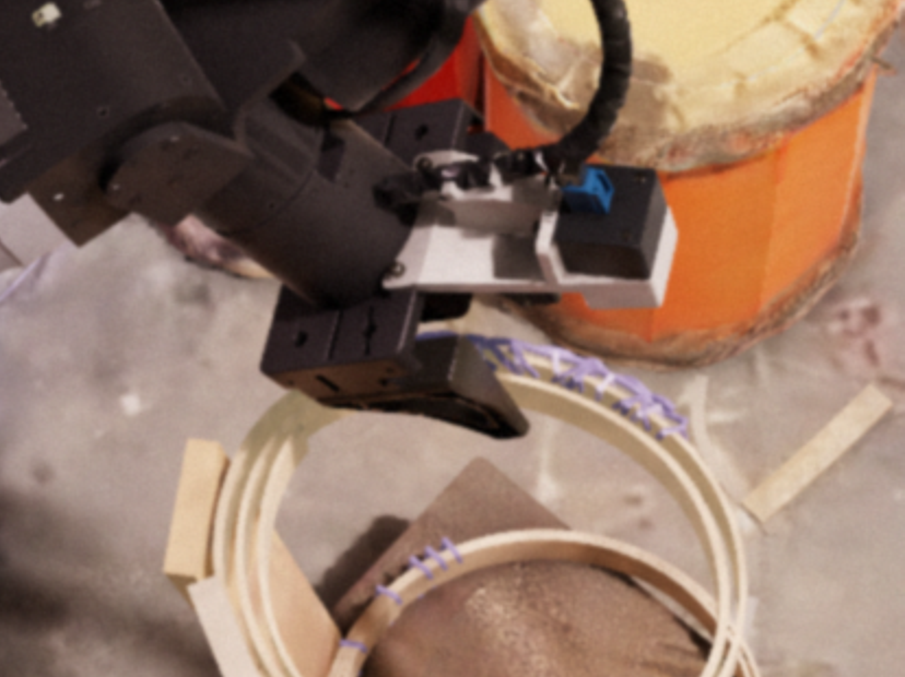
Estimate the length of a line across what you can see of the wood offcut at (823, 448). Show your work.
Physical size ≈ 8.3 cm
Edge pixels: (752, 514), (882, 395)
Apparent size = √((882 - 752)² + (514 - 395)²) = 176 px
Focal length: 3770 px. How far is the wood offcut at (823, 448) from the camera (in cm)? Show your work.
Depth = focal length × physical size / apparent size = 3770 × 8.3 / 176 = 177.8 cm
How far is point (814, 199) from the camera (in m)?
1.633
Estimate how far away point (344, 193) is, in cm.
124.4
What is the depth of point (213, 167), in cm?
118.0
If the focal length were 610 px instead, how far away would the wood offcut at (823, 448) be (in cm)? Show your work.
Depth = focal length × physical size / apparent size = 610 × 8.3 / 176 = 28.8 cm
